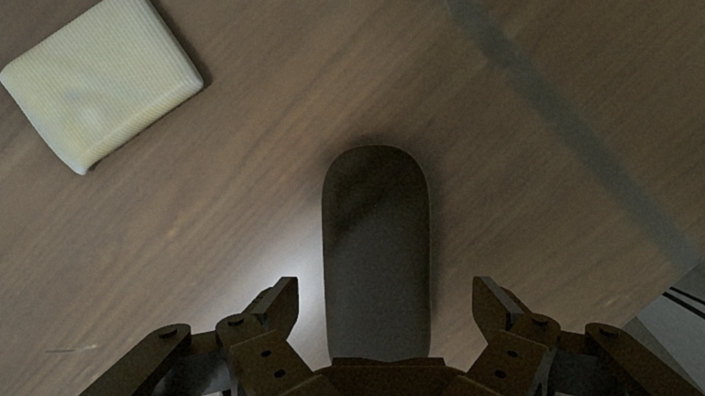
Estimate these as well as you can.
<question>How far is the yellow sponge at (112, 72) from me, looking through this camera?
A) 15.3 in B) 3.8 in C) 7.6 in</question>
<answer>C</answer>
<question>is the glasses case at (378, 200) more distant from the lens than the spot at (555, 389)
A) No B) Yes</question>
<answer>B</answer>
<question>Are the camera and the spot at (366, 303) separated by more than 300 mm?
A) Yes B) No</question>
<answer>B</answer>
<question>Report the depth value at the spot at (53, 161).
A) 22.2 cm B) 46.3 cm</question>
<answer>A</answer>
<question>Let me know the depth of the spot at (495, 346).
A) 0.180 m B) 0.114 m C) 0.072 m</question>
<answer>C</answer>
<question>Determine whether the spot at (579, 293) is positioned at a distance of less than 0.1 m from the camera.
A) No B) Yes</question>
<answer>A</answer>
